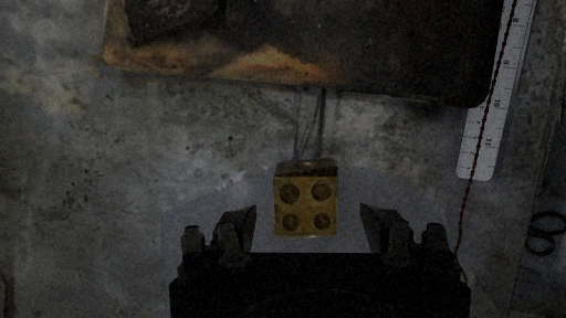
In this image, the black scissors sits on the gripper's right.
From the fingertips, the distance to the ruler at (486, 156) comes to 12.5 centimeters.
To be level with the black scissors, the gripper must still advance 27.5 centimeters.
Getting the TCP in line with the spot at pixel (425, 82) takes 6.6 centimeters right and 7.4 centimeters up.
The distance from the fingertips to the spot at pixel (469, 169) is 11.3 centimeters.
